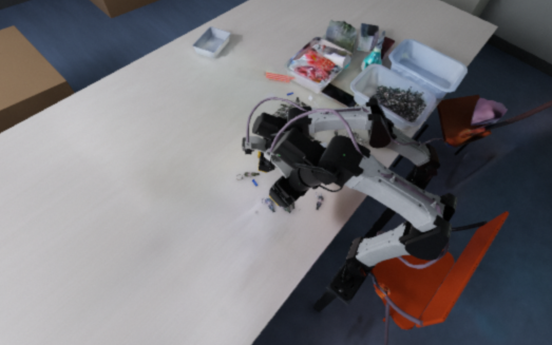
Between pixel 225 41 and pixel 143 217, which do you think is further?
pixel 225 41

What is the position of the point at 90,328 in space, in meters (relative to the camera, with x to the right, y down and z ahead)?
(-0.505, 0.427, 0.840)

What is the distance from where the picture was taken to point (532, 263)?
1.730 metres

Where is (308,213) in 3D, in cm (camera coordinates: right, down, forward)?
(11.6, 14.5, 105.0)

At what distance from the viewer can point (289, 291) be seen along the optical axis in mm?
906

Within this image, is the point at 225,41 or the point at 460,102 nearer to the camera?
the point at 225,41

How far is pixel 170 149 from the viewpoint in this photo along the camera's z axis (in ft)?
3.856

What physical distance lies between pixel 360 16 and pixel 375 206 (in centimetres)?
113.6

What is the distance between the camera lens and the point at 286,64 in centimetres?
136.6

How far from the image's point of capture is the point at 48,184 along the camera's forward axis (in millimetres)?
1075

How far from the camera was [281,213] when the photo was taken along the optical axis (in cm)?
104.6

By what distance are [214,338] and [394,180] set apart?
658mm

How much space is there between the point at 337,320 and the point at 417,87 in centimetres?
120.3

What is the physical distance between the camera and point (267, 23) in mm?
1648

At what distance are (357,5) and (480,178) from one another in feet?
4.700

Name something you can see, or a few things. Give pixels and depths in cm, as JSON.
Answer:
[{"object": "black phone", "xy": [340, 98], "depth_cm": 134.7}, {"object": "grey green plastic bag", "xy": [347, 37], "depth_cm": 145.6}, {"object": "white plastic tub", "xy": [368, 75], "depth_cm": 136.3}]

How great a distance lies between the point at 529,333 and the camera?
151.9 cm

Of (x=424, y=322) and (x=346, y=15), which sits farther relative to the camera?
(x=346, y=15)
